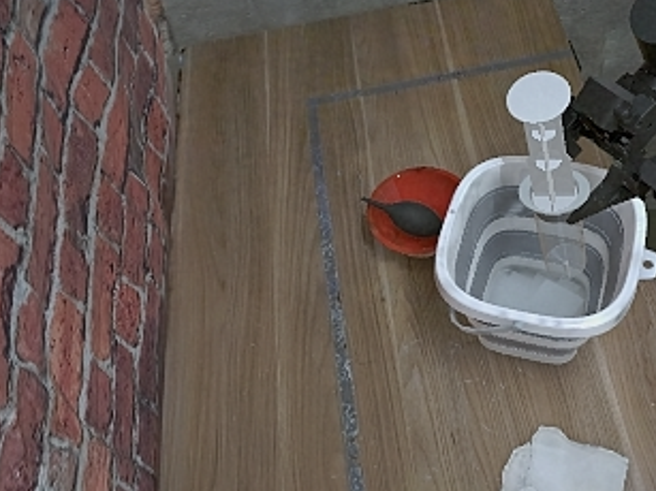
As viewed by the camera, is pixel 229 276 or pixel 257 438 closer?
pixel 257 438

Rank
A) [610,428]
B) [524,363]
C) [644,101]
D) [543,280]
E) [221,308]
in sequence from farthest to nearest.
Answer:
[221,308] → [543,280] → [524,363] → [610,428] → [644,101]

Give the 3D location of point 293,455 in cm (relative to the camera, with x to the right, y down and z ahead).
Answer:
(-4.5, 28.6, 93.2)

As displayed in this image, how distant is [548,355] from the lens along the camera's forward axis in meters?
0.900

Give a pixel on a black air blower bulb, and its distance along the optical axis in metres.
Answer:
(409,214), 1.044 metres

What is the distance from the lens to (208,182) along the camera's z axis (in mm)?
1247

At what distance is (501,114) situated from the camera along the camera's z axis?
120.1 cm

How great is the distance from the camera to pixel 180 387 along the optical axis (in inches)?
40.50

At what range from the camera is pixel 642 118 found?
0.597m

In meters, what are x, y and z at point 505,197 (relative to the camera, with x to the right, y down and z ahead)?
(0.239, -0.064, 0.922)

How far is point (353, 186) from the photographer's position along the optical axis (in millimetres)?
1176

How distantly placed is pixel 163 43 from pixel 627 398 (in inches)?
44.23

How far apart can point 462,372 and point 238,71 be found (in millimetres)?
769

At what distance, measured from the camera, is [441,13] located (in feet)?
4.519

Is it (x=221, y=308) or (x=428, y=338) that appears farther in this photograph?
(x=221, y=308)

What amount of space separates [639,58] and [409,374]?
1056mm

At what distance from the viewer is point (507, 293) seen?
998 mm

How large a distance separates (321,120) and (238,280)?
349 millimetres
